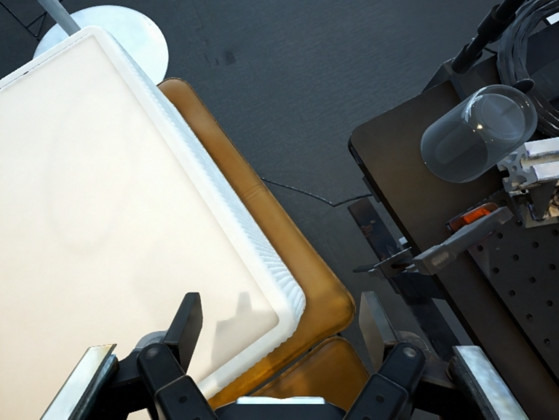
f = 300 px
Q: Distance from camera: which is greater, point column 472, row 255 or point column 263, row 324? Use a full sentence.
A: Looking at point column 472, row 255 and point column 263, row 324, the one further back is point column 472, row 255.
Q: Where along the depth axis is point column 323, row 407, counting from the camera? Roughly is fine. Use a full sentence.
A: The distance from the camera to point column 323, row 407 is 4 inches.
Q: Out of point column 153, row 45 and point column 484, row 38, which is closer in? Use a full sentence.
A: Of point column 484, row 38 and point column 153, row 45, the one nearer the lens is point column 484, row 38.
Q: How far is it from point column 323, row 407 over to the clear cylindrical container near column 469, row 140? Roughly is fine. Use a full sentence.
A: As the crow flies, point column 323, row 407 to the clear cylindrical container near column 469, row 140 is 10 inches.
